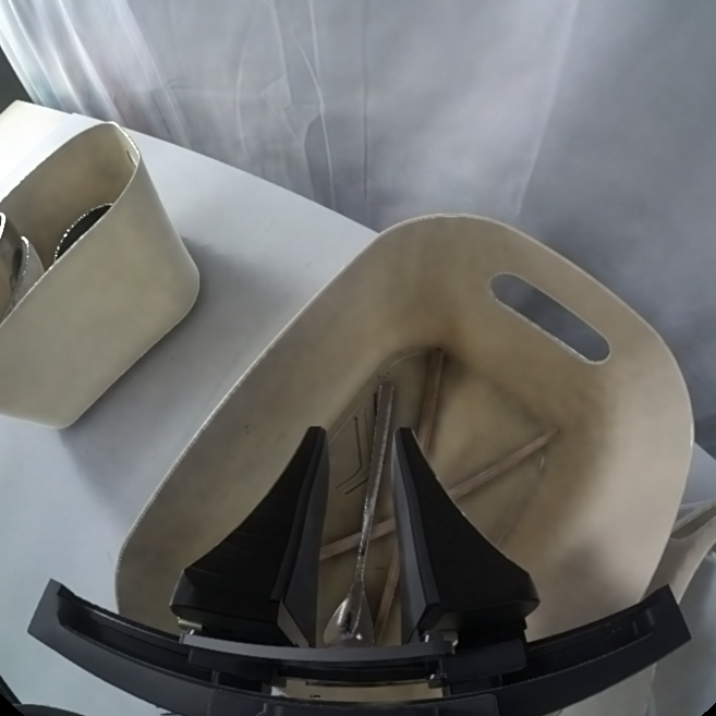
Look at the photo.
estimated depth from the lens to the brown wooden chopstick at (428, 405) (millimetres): 242
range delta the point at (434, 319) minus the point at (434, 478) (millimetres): 134
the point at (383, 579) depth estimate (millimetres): 212
